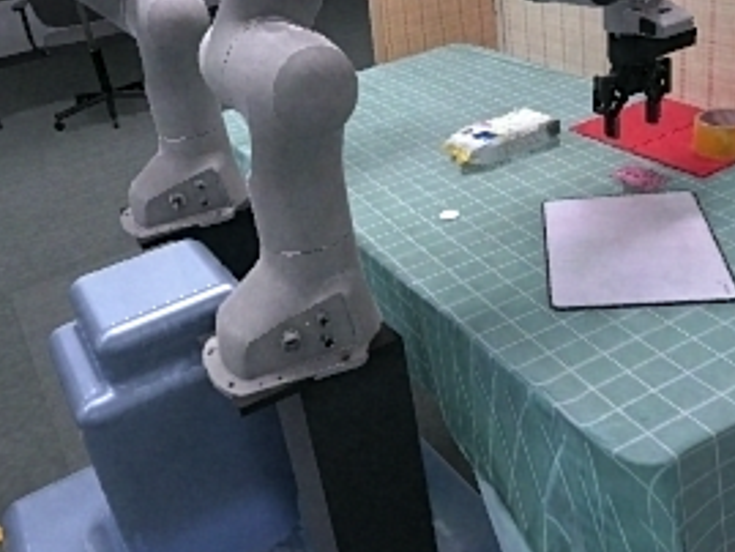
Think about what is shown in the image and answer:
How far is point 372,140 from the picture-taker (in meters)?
1.58

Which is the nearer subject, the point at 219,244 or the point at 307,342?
the point at 307,342

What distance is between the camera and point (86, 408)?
3.496ft

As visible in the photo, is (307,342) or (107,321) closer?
(307,342)

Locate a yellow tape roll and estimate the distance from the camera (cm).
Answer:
(717, 138), 124.9 cm

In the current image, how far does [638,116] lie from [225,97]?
2.960 feet

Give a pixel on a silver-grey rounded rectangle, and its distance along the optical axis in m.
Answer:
[687, 260], 1.027 m

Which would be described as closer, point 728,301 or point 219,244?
point 728,301

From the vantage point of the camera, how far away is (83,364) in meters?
1.14

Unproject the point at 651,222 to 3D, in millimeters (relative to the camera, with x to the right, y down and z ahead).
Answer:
(403, -78, 1125)

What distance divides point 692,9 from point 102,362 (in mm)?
1158

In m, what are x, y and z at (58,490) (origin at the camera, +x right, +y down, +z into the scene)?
(-0.555, 0.380, 1.535)

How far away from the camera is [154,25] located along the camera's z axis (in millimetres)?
1155

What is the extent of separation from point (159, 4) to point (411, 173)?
50.5 cm

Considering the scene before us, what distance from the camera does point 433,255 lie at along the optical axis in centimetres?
115.4

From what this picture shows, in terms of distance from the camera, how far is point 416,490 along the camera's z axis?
1116 mm

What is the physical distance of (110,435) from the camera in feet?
3.53

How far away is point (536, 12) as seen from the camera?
1.82 metres

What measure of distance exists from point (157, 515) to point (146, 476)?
0.07 m
